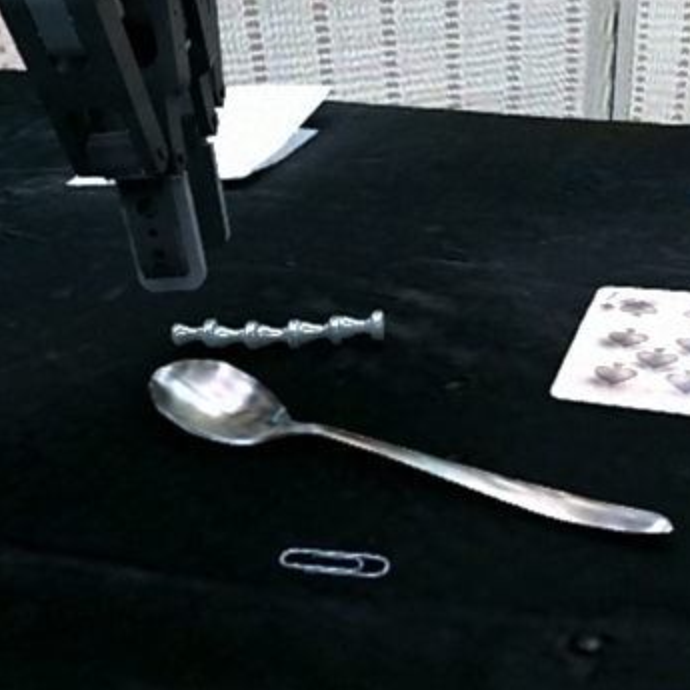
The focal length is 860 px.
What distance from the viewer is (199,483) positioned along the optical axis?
0.811 feet

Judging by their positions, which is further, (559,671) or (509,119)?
(509,119)

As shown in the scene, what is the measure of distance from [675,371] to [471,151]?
11.48 inches

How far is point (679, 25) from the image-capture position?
0.850m

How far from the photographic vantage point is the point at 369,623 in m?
0.190

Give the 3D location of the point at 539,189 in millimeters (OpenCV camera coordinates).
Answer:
(102, -81, 454)

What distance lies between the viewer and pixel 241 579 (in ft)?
0.683

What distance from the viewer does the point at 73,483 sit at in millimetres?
254

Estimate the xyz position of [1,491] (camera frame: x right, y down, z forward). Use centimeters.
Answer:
(-10.2, 4.4, 25.5)

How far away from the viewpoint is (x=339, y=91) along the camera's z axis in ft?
2.999

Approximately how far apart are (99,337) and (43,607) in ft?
0.513

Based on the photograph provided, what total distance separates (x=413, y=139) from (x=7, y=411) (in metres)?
0.352

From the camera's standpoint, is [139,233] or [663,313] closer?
[139,233]

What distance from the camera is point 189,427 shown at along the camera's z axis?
10.26 inches

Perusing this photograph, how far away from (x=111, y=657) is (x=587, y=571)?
11.1 cm

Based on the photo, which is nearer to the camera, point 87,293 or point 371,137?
point 87,293

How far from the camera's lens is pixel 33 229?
0.486 m
